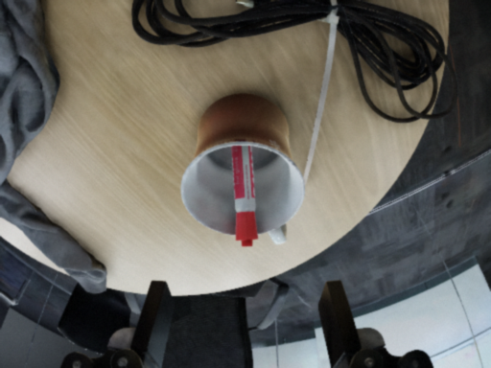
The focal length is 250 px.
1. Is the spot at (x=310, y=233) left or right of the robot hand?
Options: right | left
right
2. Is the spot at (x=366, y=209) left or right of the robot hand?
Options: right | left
right
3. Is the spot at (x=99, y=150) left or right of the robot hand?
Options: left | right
left
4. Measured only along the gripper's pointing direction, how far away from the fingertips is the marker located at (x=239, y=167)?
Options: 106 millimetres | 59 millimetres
106 millimetres
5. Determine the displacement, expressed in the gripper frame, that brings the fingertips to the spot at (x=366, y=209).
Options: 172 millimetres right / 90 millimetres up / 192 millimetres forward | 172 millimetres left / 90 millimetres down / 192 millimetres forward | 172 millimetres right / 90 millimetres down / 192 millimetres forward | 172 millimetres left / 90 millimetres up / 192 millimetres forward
172 millimetres right / 90 millimetres down / 192 millimetres forward
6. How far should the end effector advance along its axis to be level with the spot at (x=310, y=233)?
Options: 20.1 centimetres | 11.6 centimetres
20.1 centimetres
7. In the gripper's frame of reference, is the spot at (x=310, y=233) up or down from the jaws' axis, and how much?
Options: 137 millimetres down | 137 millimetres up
137 millimetres down
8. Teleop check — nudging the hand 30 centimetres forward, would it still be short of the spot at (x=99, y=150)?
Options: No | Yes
No
